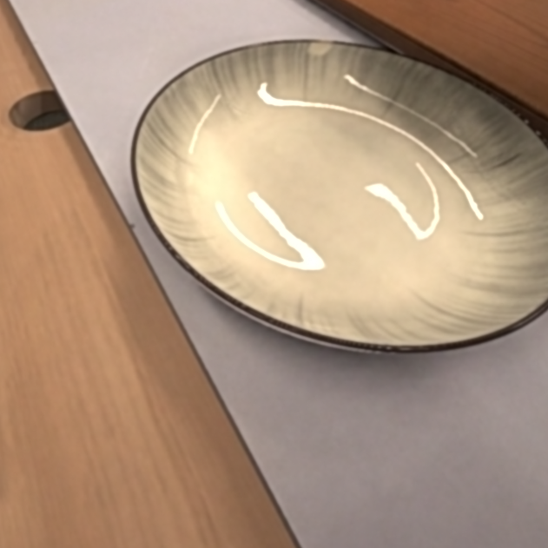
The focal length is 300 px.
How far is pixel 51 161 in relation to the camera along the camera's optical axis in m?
0.169

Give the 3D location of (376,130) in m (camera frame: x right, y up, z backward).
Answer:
(0.054, 0.083, -0.186)

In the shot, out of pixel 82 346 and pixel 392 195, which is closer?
pixel 82 346

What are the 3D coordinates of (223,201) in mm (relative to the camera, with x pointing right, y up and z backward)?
(-28, 35, -142)

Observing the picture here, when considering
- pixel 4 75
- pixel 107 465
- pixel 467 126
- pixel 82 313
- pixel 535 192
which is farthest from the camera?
pixel 4 75

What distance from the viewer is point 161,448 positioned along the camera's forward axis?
0.111m

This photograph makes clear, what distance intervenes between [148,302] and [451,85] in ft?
0.642

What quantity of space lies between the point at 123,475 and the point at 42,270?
0.104 m

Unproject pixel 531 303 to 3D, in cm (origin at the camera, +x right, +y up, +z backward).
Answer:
(7.9, -0.9, -11.4)

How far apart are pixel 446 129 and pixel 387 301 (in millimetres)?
114

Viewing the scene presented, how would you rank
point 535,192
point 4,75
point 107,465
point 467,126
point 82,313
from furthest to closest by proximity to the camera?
point 4,75
point 467,126
point 535,192
point 82,313
point 107,465

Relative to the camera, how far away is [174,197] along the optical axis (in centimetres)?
13.0

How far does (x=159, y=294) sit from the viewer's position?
5.54 inches

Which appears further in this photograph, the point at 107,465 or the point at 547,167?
the point at 547,167

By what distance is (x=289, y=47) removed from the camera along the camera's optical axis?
0.580 feet

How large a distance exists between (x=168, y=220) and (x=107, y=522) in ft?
0.368

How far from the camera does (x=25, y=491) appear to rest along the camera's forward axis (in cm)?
9.5

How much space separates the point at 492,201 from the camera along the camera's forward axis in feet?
0.526

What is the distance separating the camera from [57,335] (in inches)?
4.79

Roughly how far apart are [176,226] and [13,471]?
0.112m

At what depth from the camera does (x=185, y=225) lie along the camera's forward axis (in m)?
0.124

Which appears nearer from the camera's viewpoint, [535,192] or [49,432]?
[49,432]
